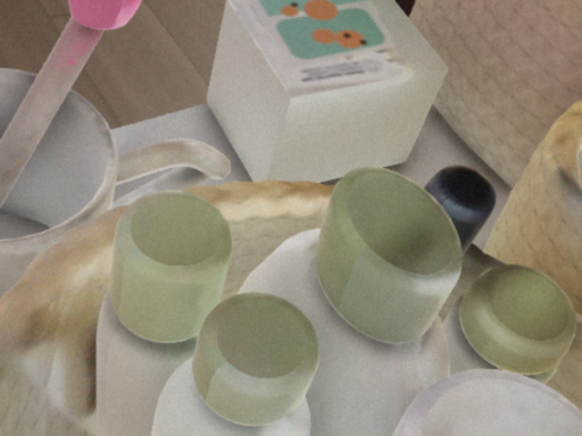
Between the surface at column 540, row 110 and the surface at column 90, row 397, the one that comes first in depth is the surface at column 90, row 397.
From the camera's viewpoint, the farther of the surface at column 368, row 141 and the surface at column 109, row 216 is the surface at column 368, row 141.
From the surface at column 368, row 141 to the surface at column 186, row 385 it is 20.4 cm.
